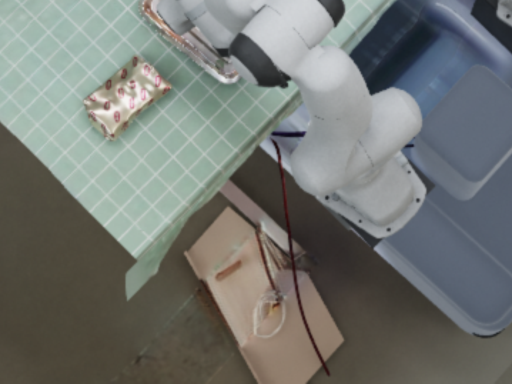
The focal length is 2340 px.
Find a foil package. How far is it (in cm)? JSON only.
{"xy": [147, 82], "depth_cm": 452.7}
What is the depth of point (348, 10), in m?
4.581
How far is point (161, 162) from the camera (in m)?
4.537
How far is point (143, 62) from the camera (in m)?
4.537
